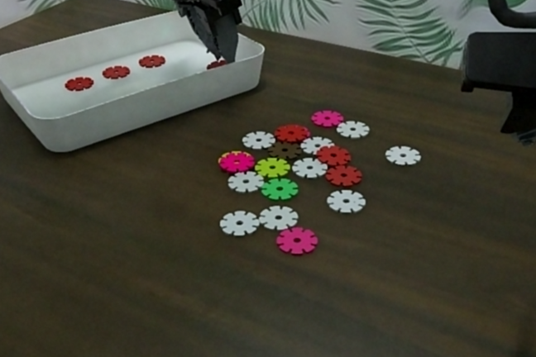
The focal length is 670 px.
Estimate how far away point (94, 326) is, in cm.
46.2
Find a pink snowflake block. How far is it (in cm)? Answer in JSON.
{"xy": [308, 239], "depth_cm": 52.9}
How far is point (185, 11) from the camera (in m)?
0.73
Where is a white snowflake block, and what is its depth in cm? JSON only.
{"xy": [411, 155], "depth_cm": 62.4}
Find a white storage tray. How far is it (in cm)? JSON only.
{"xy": [107, 116], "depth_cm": 65.2}
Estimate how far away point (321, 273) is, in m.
0.50
